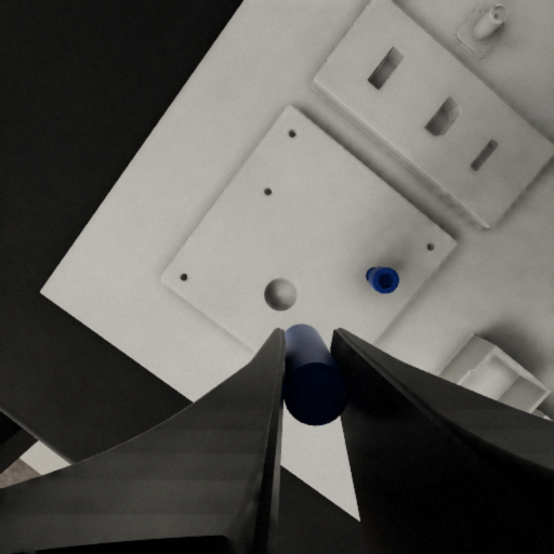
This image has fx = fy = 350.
less depth (pixel x=49, y=134 vs the blue peg located at x=304, y=381): The blue peg located at x=304, y=381
3D dist pixel x=49, y=134 to pixel x=380, y=171: 18 centimetres
real distance pixel x=407, y=318 to the blue peg located at x=304, y=381: 13 centimetres
depth at pixel x=407, y=318: 19 centimetres
